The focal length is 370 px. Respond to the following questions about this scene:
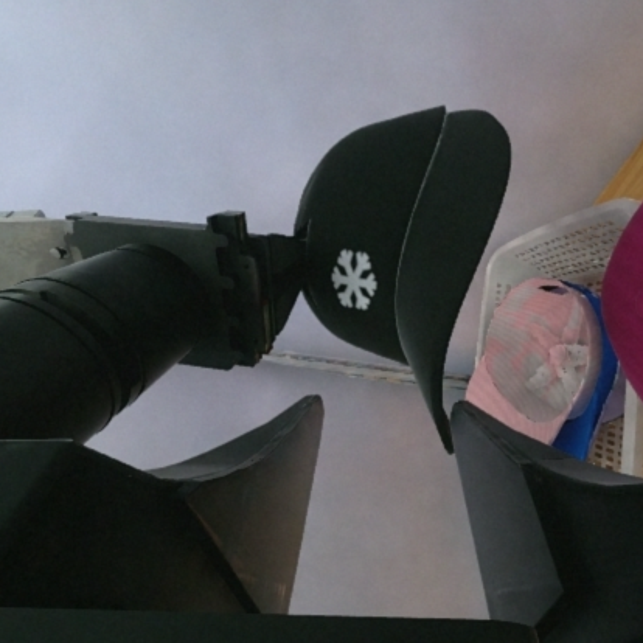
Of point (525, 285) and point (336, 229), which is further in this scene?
point (525, 285)

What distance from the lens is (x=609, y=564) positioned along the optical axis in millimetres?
51

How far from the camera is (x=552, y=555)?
6.3 cm

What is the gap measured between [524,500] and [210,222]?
0.15 meters

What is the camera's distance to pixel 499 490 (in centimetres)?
8.8

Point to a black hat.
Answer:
[375, 271]

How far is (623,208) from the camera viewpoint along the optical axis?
0.32 metres

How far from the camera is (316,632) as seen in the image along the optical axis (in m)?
0.02

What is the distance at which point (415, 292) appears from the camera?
0.522ft

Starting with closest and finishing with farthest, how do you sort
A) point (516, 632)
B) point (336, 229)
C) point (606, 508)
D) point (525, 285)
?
point (516, 632), point (606, 508), point (336, 229), point (525, 285)

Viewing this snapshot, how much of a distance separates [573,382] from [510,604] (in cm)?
43.8

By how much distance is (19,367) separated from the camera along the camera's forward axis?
0.367 ft

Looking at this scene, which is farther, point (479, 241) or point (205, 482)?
point (479, 241)

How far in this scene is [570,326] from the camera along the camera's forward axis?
438 millimetres

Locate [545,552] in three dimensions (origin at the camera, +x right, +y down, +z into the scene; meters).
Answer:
(0.042, 0.042, 0.065)

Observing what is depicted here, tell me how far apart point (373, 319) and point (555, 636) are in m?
0.16

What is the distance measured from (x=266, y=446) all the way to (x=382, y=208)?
0.14 meters

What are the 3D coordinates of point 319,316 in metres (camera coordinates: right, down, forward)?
(0.001, -0.005, 0.251)
